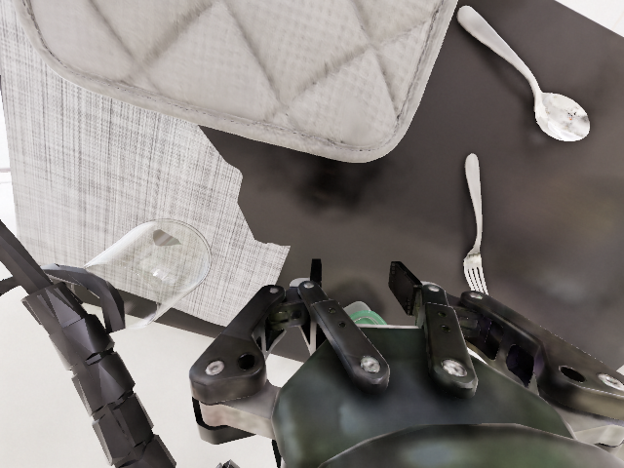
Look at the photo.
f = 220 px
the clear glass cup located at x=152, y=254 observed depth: 188 millimeters
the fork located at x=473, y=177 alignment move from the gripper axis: right by 144 millimeters, up by 66 millimeters
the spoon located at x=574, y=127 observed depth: 216 millimeters
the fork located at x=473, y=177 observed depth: 239 millimeters
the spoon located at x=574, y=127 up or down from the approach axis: up
